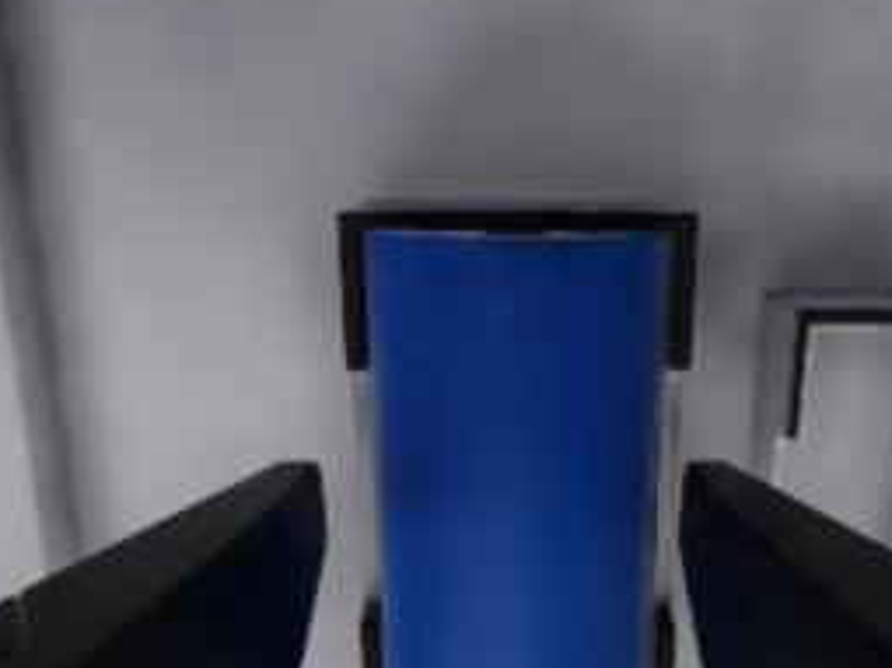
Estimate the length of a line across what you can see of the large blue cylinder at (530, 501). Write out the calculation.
Real size ~ 3.0 cm
Edges: (378, 501), (650, 501)
Size in pixels = 650 - 378 = 272 px
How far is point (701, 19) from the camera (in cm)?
10.0
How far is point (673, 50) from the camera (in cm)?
10.1
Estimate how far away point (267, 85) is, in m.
0.102
